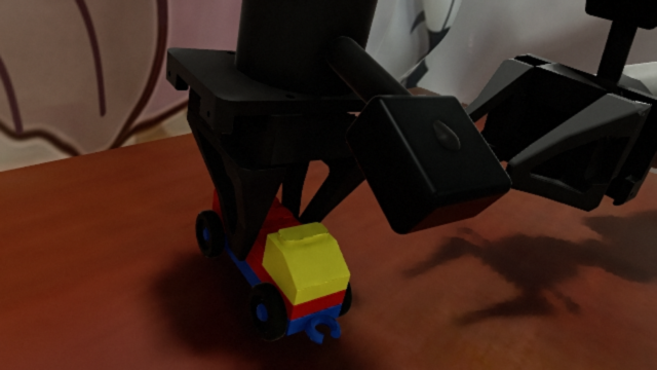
Q: Need to know if the black wheel at pixel 277,324 is further from the camera than the surface at 143,285. Reply YES or NO.
A: NO
Q: Work out how far the surface at 525,236 is from the camera's viewpoint. (in millimeters)
A: 408 millimetres
Q: the depth at the surface at 417,110, in millimeters?
A: 150 millimetres
Q: Give an estimate of the distance between the surface at 417,110 and the black wheel at pixel 277,324. (in millimeters)
A: 121 millimetres
